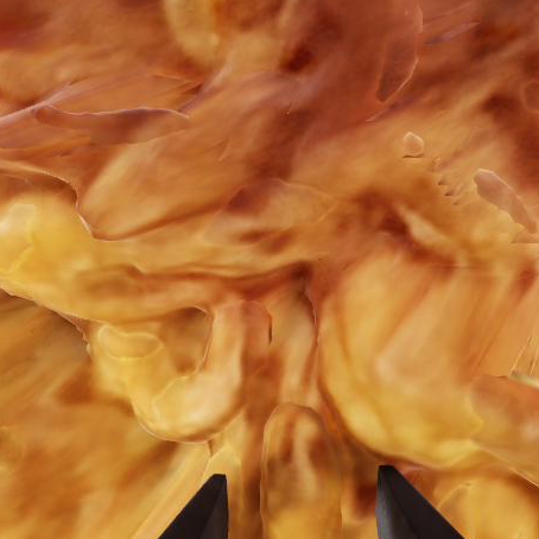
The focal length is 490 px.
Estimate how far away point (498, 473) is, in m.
0.114
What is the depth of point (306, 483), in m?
0.104
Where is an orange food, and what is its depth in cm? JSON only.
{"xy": [293, 501], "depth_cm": 10.2}
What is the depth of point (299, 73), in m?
0.118
